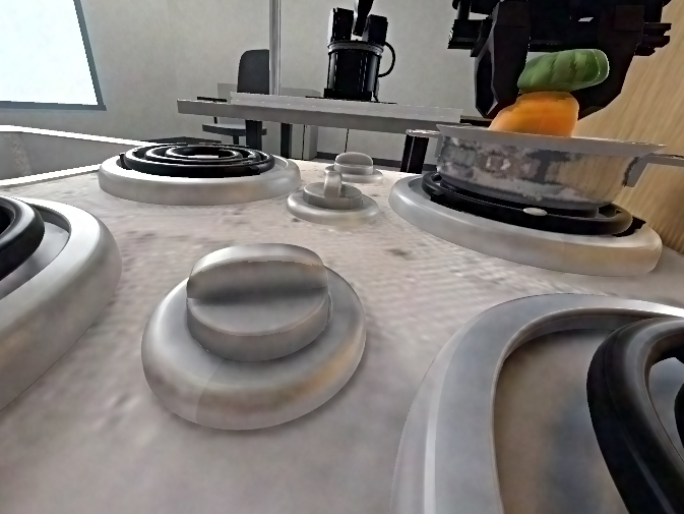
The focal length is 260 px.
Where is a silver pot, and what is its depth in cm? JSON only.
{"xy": [526, 176], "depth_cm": 11.7}
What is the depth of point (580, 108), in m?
0.13
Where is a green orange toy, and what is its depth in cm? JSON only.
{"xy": [571, 67], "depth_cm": 11.8}
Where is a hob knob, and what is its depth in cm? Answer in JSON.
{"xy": [269, 303], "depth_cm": 6.0}
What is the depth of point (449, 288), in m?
0.09
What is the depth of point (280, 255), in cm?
6.2
